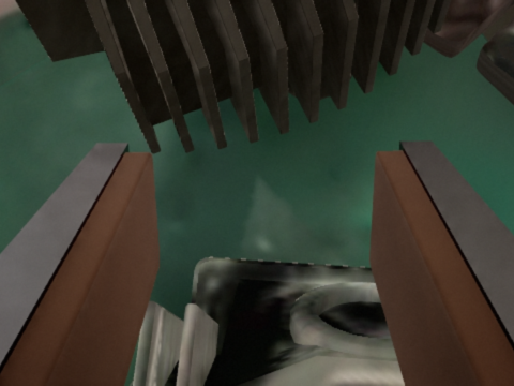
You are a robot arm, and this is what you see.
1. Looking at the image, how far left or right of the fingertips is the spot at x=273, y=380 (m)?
right 0.002 metres
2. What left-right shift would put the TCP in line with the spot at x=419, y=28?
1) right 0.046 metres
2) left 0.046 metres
1) right 0.046 metres
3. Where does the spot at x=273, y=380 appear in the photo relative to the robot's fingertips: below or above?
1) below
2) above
1) below
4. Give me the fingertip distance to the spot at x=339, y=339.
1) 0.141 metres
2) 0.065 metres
2) 0.065 metres
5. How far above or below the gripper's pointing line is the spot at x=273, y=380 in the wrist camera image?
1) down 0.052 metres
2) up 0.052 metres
1) down 0.052 metres
